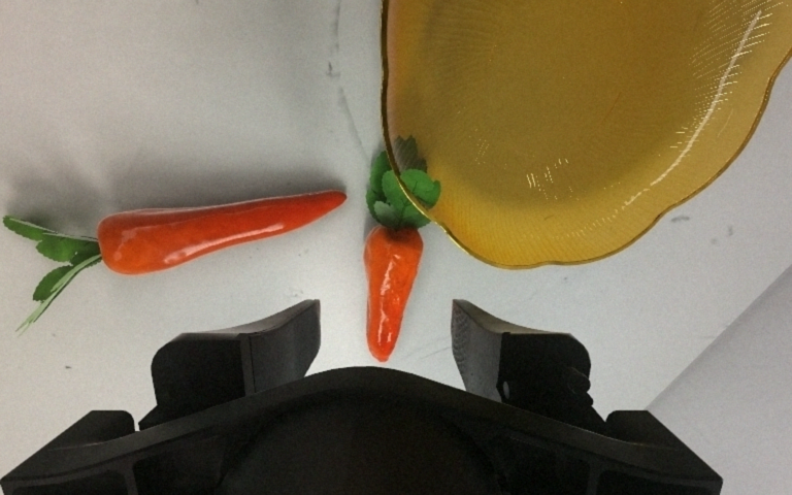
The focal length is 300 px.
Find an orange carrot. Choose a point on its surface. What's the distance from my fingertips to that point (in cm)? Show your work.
Where the fingertips would meet: pixel (384, 322), depth ≈ 15.2 cm
Orange carrot: pixel (394, 232), depth ≈ 21.2 cm
Forward = object depth - fingertip depth = 21.2 - 15.2 = 6.0 cm
Right of the fingertips ≈ 0.4 cm
Down from the fingertips ≈ -4.8 cm
Distance = √(forward² + right² + down²) = √(6.0² + 0.4² + (-4.8)²) = 7.7 cm
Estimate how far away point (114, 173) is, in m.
0.180
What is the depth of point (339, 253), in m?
0.230
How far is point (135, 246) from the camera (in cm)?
16.5
